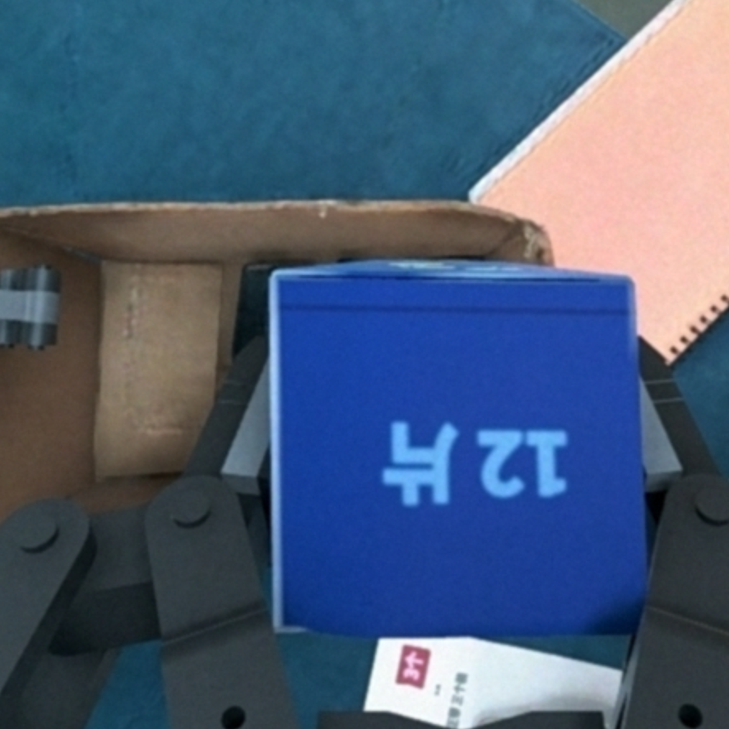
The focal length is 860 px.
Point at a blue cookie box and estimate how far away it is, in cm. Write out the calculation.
Location: (489, 402)
Edges: (456, 261), (460, 638)
Apparent span = √((460 − 456)² + (638 − 261)²) = 377 px
Actual span ≈ 4.5 cm
Distance from the camera = focal length × actual span ÷ apparent span = 860 × 4.5 ÷ 377 = 10.3 cm
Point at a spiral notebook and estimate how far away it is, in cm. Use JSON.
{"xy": [657, 140], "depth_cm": 49.6}
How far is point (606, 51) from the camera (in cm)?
50.9
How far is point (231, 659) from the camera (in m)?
0.091
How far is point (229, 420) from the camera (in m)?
0.130
